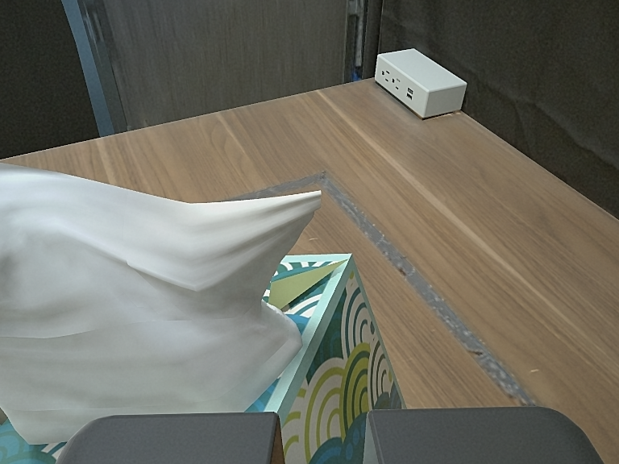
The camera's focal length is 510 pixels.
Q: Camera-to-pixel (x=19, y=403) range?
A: 5.5 inches
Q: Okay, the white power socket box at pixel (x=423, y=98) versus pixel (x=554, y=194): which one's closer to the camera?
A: pixel (x=554, y=194)
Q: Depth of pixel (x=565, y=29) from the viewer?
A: 22.9 inches
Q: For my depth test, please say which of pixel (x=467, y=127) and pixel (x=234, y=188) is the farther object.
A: pixel (x=467, y=127)
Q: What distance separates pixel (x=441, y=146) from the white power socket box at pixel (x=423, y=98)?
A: 3.2 inches
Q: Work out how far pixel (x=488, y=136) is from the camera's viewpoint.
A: 28.8 inches
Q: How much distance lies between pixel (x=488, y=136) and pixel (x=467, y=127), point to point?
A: 1.3 inches
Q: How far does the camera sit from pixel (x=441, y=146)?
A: 28.1 inches
